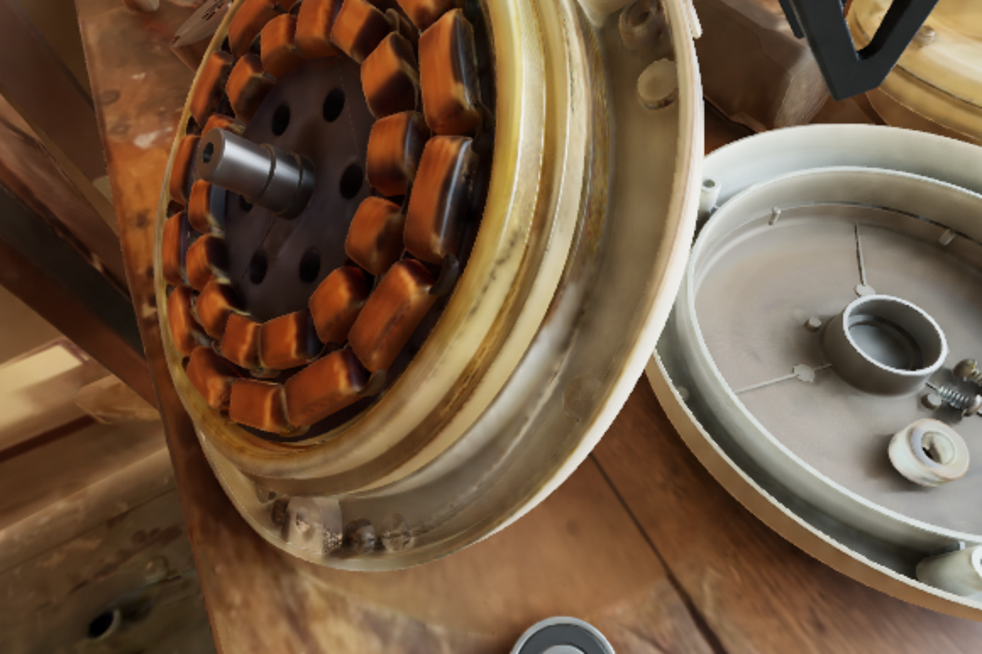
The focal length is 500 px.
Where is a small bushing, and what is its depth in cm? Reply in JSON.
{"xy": [948, 451], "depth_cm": 16.6}
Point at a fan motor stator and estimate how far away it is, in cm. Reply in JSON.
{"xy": [383, 236], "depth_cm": 10.0}
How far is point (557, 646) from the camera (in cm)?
13.8
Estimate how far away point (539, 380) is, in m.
0.107
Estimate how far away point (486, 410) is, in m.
0.104
